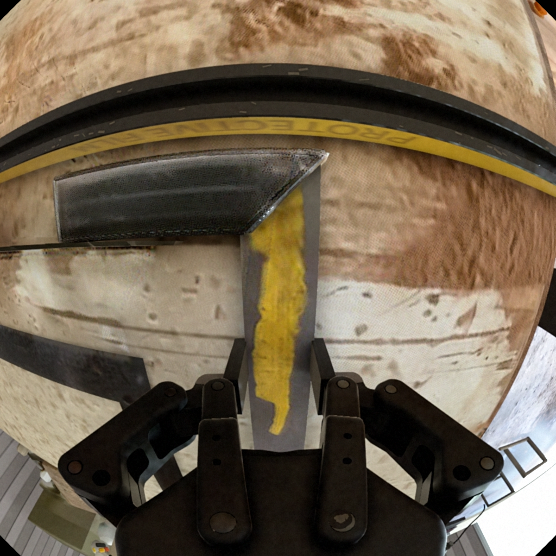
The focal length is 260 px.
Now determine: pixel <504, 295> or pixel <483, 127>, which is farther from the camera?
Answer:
Pixel <504, 295>
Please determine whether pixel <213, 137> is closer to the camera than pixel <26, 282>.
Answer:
Yes
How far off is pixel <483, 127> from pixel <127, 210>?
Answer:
19.5 cm
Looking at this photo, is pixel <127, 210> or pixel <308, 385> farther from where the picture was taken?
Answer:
Pixel <308, 385>
